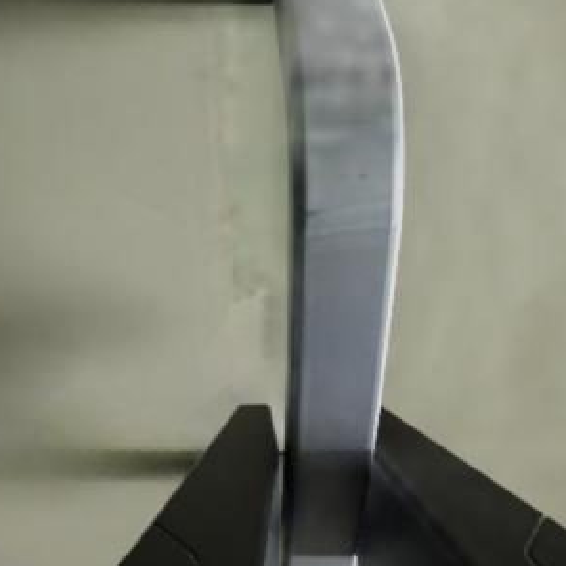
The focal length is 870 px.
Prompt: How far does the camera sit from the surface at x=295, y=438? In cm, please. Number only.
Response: 9.0

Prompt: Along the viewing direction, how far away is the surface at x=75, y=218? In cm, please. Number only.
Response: 11.0

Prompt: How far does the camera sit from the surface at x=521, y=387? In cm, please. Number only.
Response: 13.8

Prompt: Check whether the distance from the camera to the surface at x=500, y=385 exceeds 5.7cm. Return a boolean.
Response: True

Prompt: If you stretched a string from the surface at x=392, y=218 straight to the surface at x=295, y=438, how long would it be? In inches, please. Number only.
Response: 1.1

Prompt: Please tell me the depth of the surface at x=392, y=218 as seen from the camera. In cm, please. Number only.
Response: 7.3

